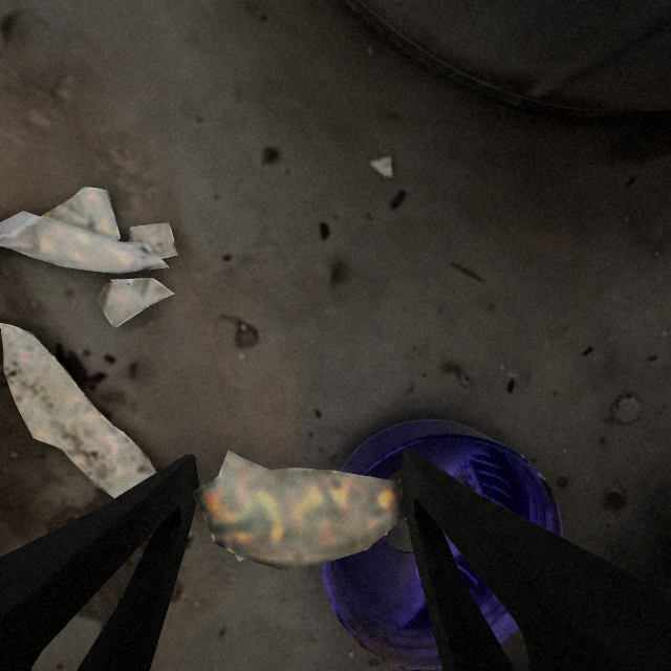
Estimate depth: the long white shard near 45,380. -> Maybe 153 mm.
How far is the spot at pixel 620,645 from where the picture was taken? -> About 38 mm from the camera.
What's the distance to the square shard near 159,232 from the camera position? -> The square shard near 159,232 sits about 155 mm away.
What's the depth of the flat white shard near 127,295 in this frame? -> Maybe 156 mm.
